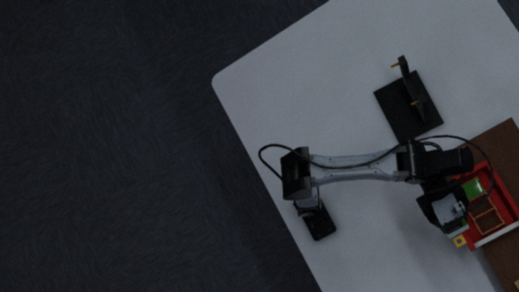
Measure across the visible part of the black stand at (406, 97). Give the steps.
Actual span ≈ 13.0 cm
Edge pixels: (382, 110), (425, 88)
Apparent span = √((425 - 382)² + (110 - 88)²) = 48 px
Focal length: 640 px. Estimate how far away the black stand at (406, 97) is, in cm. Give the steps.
Distance = focal length × actual span / apparent span = 640 × 13.0 / 48 = 173.3 cm
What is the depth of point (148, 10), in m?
2.866
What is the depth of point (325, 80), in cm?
182.6
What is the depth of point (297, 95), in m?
1.842
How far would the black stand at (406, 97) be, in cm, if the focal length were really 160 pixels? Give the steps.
Distance = focal length × actual span / apparent span = 160 × 13.0 / 48 = 43.3 cm
